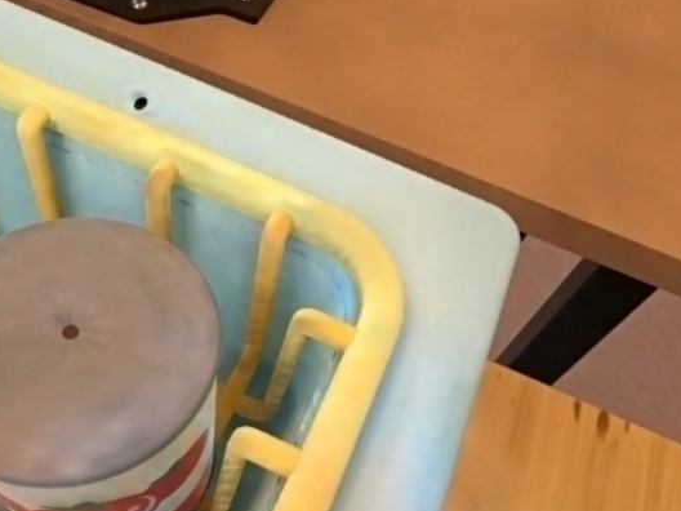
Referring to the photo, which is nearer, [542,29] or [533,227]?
[533,227]

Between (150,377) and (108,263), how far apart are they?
2.1cm

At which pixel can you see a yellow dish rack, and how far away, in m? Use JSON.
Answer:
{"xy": [205, 173], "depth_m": 0.130}

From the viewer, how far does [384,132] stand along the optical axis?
1.013ft

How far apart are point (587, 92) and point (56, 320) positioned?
0.319 meters

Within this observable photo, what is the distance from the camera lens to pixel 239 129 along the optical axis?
0.481ft

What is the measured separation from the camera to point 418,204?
0.143 m

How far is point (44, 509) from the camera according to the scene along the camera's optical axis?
0.098 m

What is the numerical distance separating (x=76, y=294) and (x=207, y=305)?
0.066 feet

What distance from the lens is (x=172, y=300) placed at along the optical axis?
104mm

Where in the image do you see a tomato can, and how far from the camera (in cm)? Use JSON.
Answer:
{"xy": [106, 346], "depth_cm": 9.7}

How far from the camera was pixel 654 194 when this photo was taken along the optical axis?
12.45 inches

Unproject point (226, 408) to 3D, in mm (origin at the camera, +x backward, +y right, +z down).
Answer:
(-156, -27, 37)

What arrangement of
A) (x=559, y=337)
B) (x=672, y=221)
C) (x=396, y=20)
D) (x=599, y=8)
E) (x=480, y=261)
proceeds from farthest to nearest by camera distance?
1. (x=559, y=337)
2. (x=599, y=8)
3. (x=396, y=20)
4. (x=672, y=221)
5. (x=480, y=261)

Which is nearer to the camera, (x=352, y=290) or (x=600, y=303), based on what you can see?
(x=352, y=290)

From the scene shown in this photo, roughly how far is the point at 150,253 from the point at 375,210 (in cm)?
5.1

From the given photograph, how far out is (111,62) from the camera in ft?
0.498

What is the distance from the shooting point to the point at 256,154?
14.3 centimetres

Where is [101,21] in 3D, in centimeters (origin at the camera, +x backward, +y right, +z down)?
(-31.9, -11.6, -11.3)
